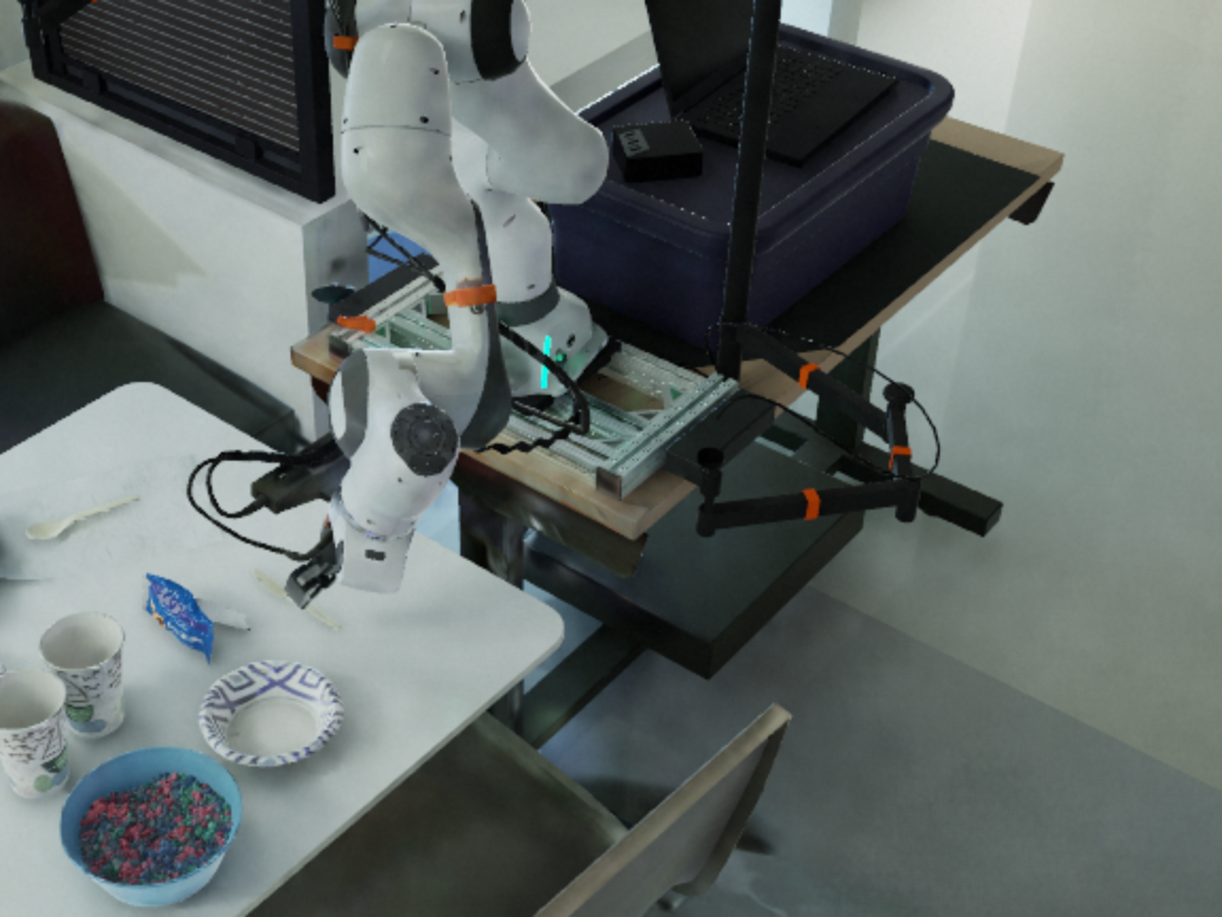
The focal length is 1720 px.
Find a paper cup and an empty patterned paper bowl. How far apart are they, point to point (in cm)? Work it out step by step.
Paper cup: at (71, 654), depth: about 183.4 cm
Empty patterned paper bowl: at (264, 712), depth: about 185.6 cm
Difference across the image: about 21.3 cm
Depth difference = 185.6 - 183.4 = 2.2 cm
Total distance = sqrt(difference across the image^2 + depth difference^2) = sqrt(21.3^2 + 2.2^2) = 21.4 cm
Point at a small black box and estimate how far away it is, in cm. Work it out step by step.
Position in the image: (643, 147)
Opposite edges: (613, 155), (702, 147)
Size in pixels = sqrt((702 - 613)^2 + (155 - 147)^2) = 89 px
Physical size: about 12.3 cm
Depth = focal length * physical size / size in pixels = 1720 * 12.3 / 89 = 237.7 cm
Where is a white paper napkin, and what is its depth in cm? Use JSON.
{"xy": [96, 542], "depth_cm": 208.1}
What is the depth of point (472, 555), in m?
2.490
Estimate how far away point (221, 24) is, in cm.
252.7
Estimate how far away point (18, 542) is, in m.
2.080
